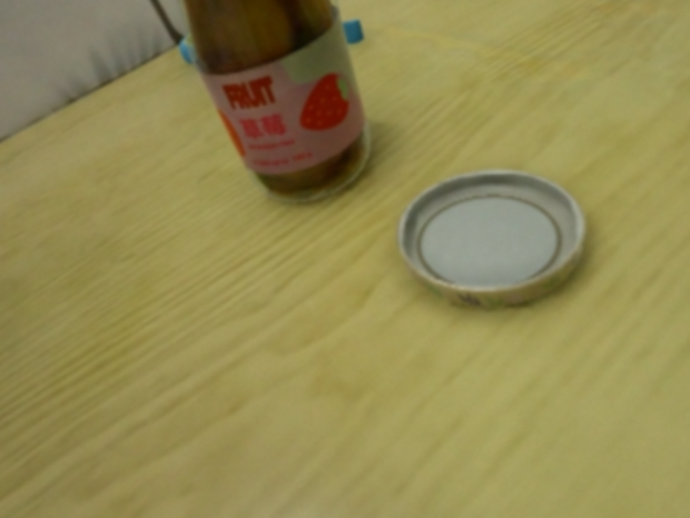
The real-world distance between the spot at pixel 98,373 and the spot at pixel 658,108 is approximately 24.4 cm.
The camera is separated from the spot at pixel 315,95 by 17.0 cm.
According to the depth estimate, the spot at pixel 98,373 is 16.7 cm from the camera.
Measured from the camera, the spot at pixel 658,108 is 18.8 cm away.
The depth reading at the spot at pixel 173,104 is 34.6 cm.
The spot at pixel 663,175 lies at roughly 16.3 cm from the camera.
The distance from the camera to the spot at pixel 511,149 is 19.5 cm.
